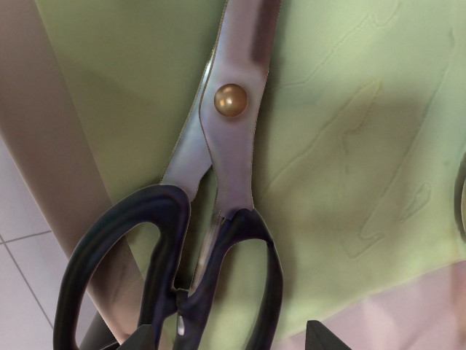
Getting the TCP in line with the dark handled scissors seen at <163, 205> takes 20 mm left and 25 mm up.
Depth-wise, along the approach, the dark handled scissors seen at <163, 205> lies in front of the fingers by 29 mm.
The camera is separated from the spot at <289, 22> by 119 mm.
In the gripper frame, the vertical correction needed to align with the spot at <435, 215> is 13 mm up.
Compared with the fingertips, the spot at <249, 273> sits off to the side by 8 mm right.
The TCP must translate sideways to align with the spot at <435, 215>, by 74 mm right.
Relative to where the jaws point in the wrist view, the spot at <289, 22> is 78 mm up.
